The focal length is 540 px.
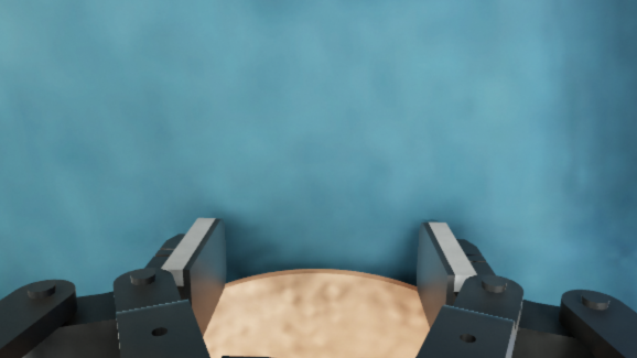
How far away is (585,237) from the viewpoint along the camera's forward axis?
0.516 ft

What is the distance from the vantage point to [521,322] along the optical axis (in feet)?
0.356

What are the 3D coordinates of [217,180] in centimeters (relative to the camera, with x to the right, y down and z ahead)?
(-2.9, 0.0, 15.6)

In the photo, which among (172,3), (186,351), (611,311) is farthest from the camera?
(172,3)

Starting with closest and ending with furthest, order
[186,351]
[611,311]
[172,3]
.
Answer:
[186,351], [611,311], [172,3]

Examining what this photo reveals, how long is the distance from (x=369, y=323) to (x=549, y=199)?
2.50 inches

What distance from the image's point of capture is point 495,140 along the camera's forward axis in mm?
150

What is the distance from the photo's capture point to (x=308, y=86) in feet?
0.484

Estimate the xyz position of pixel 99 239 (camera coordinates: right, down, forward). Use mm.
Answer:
(-65, 18, 162)

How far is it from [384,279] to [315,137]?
1.83 inches

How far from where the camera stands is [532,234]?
0.517ft

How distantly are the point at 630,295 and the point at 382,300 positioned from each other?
75 millimetres

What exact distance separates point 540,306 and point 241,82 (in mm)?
93

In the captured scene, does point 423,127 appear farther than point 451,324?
Yes

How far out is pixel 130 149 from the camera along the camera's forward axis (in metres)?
0.154

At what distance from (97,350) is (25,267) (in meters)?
0.072

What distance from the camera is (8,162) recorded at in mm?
156

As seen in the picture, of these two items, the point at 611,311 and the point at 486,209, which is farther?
the point at 486,209

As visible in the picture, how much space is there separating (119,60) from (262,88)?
0.129 ft

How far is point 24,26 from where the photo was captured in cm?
14.6

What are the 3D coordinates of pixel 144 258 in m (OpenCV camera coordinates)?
(-0.052, 0.024, 0.164)

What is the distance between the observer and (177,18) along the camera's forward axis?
144mm

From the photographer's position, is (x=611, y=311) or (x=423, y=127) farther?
(x=423, y=127)
